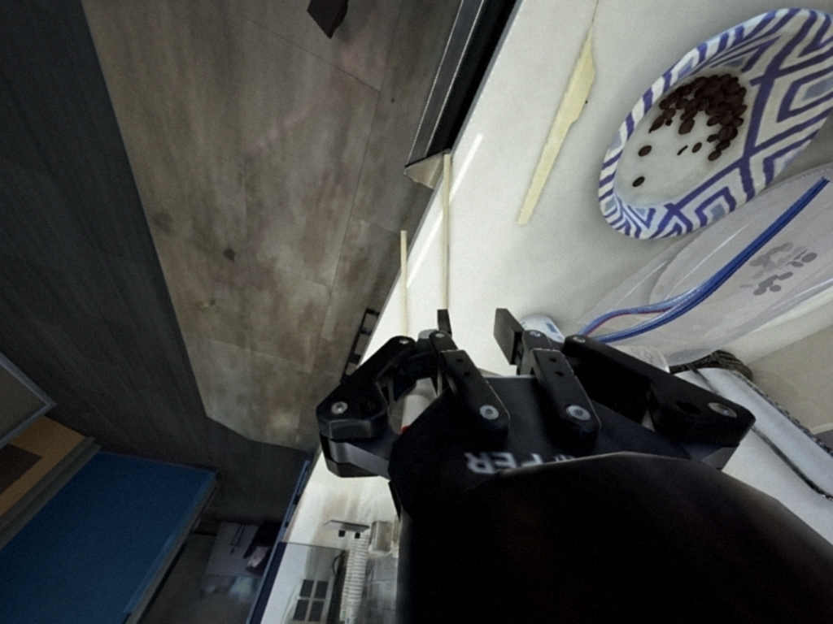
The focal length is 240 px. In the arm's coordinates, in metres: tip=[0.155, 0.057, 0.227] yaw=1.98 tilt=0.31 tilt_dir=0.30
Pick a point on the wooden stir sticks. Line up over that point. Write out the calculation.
Wooden stir sticks: pixel (446, 195)
Where the gripper would land: (454, 235)
Error right in the picture ~ -0.012 m
Error up in the picture ~ 0.045 m
Picture right, in the arm's axes = (cos(yaw), sin(yaw)) = (cos(1.98), sin(1.98)) = (-0.398, 0.917)
Picture up, in the arm's axes = (-sin(yaw), cos(yaw)) = (-0.917, -0.398)
Move = error right * picture right + error up * picture up = -0.012 * (-0.398, 0.917) + 0.045 * (-0.917, -0.398) = (-0.036, -0.029) m
Target = tip + move = (0.155, 0.057) + (-0.036, -0.029) = (0.119, 0.028) m
Length of the move = sqrt((-0.036)**2 + (-0.029)**2) = 0.046 m
Lined up before moving (within 0.02 m)? 0.046 >= 0.02, so no
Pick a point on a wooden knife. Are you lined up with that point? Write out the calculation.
Wooden knife: pixel (584, 84)
Where the gripper would land: (454, 235)
Error right in the picture ~ 0.098 m
Error up in the picture ~ 0.129 m
Picture right, in the arm's axes = (cos(yaw), sin(yaw)) = (cos(1.98), sin(1.98)) = (-0.398, 0.917)
Picture up, in the arm's axes = (-sin(yaw), cos(yaw)) = (-0.917, -0.398)
Move = error right * picture right + error up * picture up = 0.098 * (-0.398, 0.917) + 0.129 * (-0.917, -0.398) = (-0.157, 0.039) m
Target = tip + move = (0.155, 0.057) + (-0.157, 0.039) = (-0.002, 0.096) m
Length of the move = sqrt((-0.157)**2 + 0.039**2) = 0.162 m
Lined up (within 0.02 m)? 0.162 >= 0.02, so no
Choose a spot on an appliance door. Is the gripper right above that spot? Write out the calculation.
Appliance door: pixel (464, 62)
Where the gripper would land: (454, 235)
Error right in the picture ~ 0.003 m
Error up in the picture ~ 0.151 m
Picture right, in the arm's axes = (cos(yaw), sin(yaw)) = (cos(1.98), sin(1.98)) = (-0.398, 0.917)
Picture up, in the arm's axes = (-sin(yaw), cos(yaw)) = (-0.917, -0.398)
Move = error right * picture right + error up * picture up = 0.003 * (-0.398, 0.917) + 0.151 * (-0.917, -0.398) = (-0.140, -0.057) m
Target = tip + move = (0.155, 0.057) + (-0.140, -0.057) = (0.015, 0.000) m
Length of the move = sqrt((-0.140)**2 + (-0.057)**2) = 0.151 m
Lined up (within 0.02 m)? 0.151 >= 0.02, so no
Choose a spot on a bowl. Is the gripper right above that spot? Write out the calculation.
Bowl: pixel (794, 69)
Where the gripper would land: (454, 235)
Error right in the picture ~ 0.233 m
Error up in the picture ~ 0.130 m
Picture right, in the arm's axes = (cos(yaw), sin(yaw)) = (cos(1.98), sin(1.98)) = (-0.398, 0.917)
Picture up, in the arm's axes = (-sin(yaw), cos(yaw)) = (-0.917, -0.398)
Move = error right * picture right + error up * picture up = 0.233 * (-0.398, 0.917) + 0.130 * (-0.917, -0.398) = (-0.212, 0.162) m
Target = tip + move = (0.155, 0.057) + (-0.212, 0.162) = (-0.057, 0.219) m
Length of the move = sqrt((-0.212)**2 + 0.162**2) = 0.267 m
Lined up (within 0.02 m)? 0.267 >= 0.02, so no
